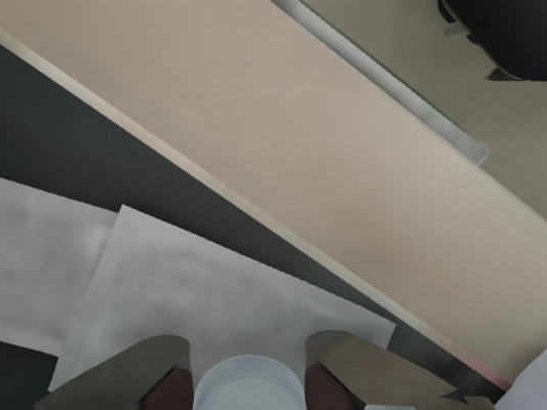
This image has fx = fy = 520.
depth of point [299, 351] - 21.9cm.
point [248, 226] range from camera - 20.8cm.
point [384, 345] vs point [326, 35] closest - Point [384, 345].
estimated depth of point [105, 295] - 21.1cm.
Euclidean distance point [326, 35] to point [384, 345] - 15.6cm.
